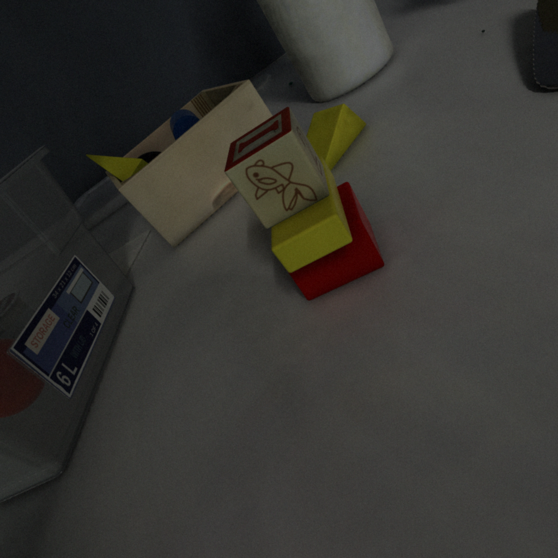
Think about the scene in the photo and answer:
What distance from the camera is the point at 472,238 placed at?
0.165 meters

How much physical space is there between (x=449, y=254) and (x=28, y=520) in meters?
0.228

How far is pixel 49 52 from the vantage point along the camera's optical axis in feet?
2.078

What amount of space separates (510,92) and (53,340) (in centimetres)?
28.1

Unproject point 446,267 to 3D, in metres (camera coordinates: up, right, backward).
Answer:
(0.005, 0.065, -0.162)

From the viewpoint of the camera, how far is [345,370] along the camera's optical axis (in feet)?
0.507

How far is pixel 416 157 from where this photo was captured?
0.754 feet

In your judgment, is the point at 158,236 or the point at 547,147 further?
the point at 158,236

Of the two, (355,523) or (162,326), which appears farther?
(162,326)

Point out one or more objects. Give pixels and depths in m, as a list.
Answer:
- letter block (281,185): 0.161 m
- yellow rectangular wooden block (300,247): 0.159 m

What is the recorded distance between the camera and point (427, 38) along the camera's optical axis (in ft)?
1.144

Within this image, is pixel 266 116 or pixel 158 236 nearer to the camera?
pixel 266 116

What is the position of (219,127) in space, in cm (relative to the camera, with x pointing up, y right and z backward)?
(11.8, -4.6, -32.5)

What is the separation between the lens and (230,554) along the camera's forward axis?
13.0 centimetres

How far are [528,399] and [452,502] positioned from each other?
0.034 m

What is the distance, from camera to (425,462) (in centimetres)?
11.6

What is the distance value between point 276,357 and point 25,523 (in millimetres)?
147

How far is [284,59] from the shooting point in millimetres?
640
